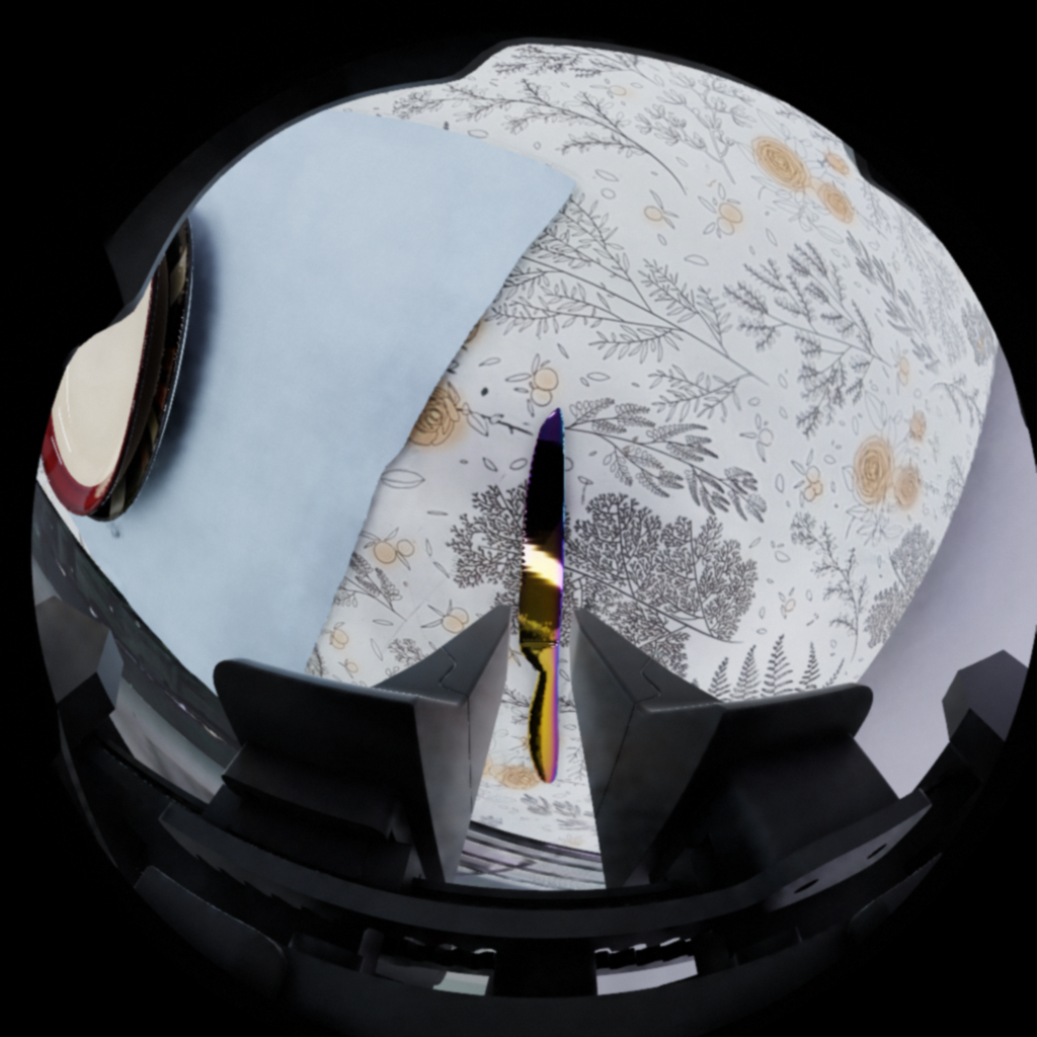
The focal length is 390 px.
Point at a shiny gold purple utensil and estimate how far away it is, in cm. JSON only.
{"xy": [548, 562], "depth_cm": 17.0}
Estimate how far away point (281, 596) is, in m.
0.184
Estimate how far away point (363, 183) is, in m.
0.130
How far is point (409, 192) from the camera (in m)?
0.132
